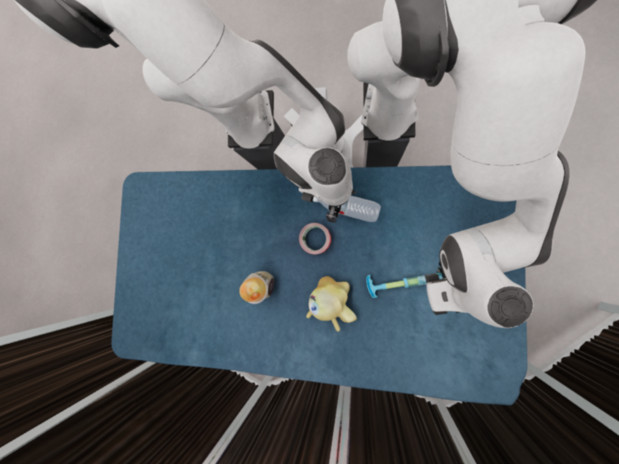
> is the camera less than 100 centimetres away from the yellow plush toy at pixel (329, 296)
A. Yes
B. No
A
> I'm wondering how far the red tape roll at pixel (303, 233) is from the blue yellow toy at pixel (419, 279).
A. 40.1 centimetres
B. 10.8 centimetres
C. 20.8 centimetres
A
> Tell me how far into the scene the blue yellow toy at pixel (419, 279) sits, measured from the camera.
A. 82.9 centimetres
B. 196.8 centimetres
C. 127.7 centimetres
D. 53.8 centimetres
A
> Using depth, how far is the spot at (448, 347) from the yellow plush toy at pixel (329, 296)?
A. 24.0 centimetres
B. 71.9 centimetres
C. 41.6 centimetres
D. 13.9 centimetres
C
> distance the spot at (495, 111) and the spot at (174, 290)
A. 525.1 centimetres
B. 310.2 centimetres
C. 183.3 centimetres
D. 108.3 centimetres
D
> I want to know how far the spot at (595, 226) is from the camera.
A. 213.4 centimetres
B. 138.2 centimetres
B
